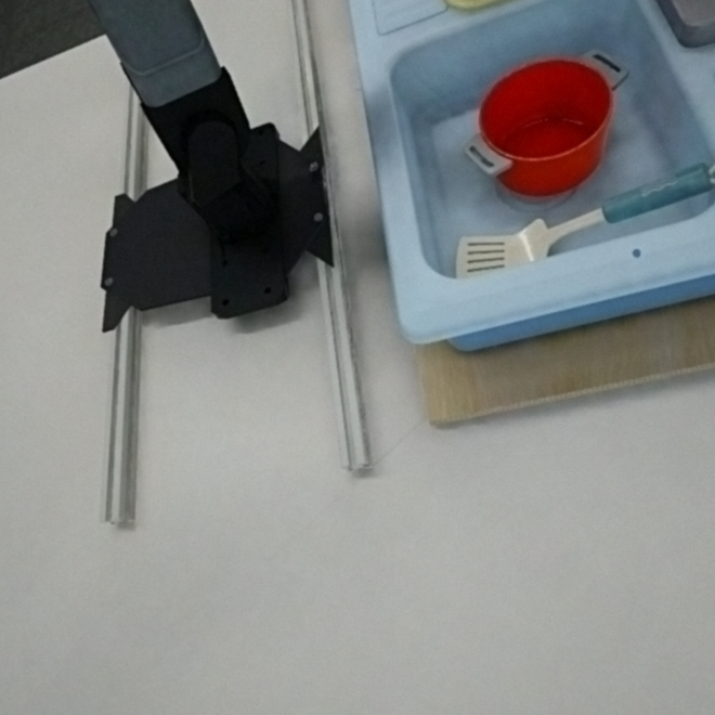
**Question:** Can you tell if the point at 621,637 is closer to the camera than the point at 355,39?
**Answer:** Yes

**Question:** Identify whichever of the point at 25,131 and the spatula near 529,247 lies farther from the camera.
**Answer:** point at 25,131

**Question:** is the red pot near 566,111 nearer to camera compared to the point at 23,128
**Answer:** Yes

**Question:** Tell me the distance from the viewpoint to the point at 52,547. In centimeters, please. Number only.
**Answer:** 48.3

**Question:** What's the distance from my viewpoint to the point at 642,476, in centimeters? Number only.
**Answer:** 35.1

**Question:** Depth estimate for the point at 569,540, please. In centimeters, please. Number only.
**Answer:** 35.1

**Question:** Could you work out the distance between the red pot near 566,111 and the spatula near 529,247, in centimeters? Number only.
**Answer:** 12.3

